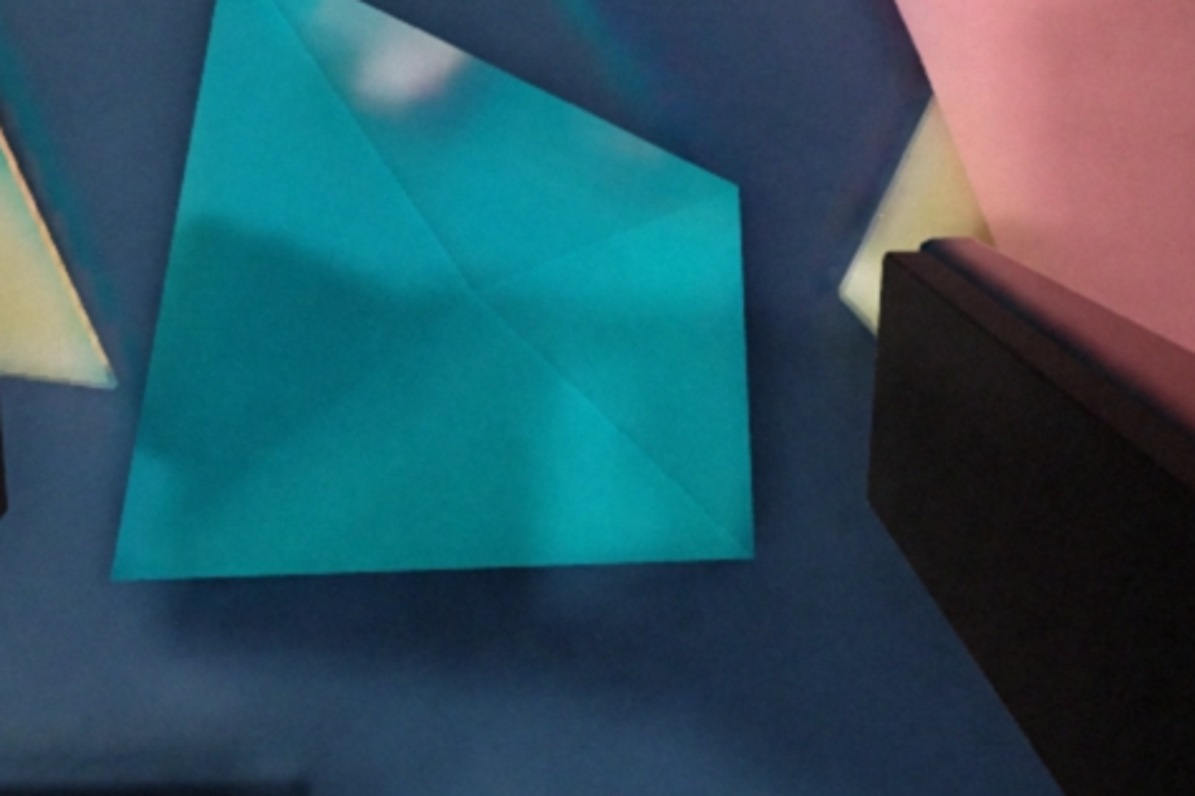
### Planning a pinch grasp on the teal paper at (x=495, y=318): how wide is it?
A) 0.056 metres
B) 0.127 metres
C) 0.084 metres
A)

### Estimate how far from the lens the teal paper at (x=495, y=318) is.
A) 0.200 metres
B) 0.477 metres
C) 0.129 metres
D) 0.309 metres
C)

